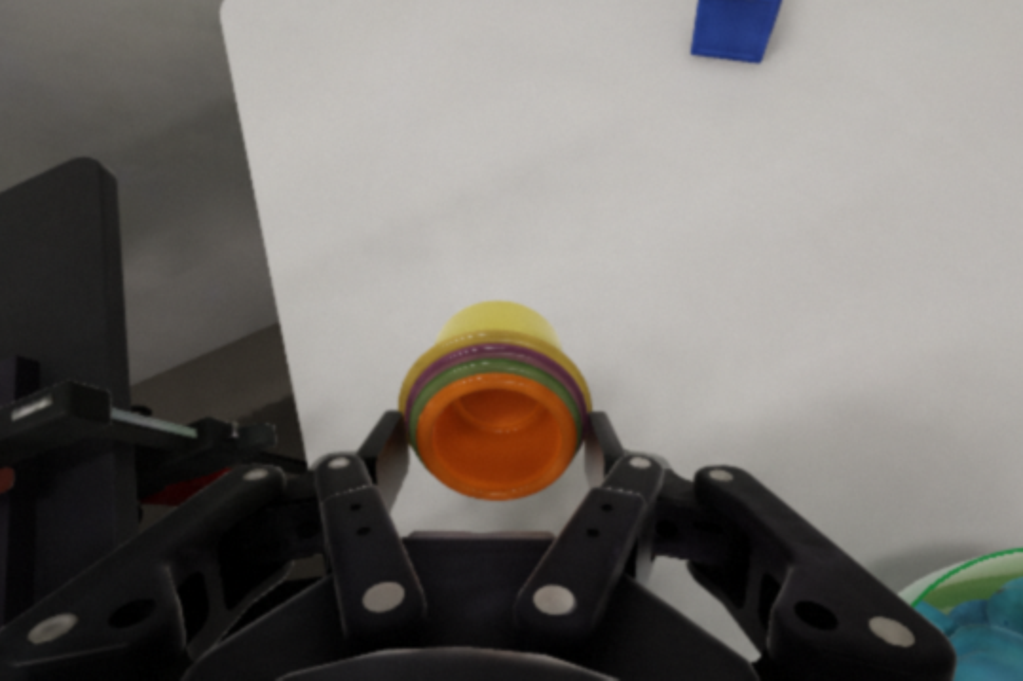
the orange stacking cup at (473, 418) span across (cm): 5.0
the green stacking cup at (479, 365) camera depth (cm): 14.9
